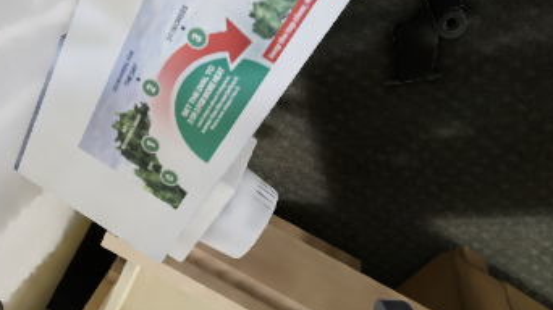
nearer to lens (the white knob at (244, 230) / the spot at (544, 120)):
the white knob at (244, 230)
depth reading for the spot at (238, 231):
33.5 centimeters
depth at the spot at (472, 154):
94.1 centimeters
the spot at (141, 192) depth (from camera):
31.6 centimeters
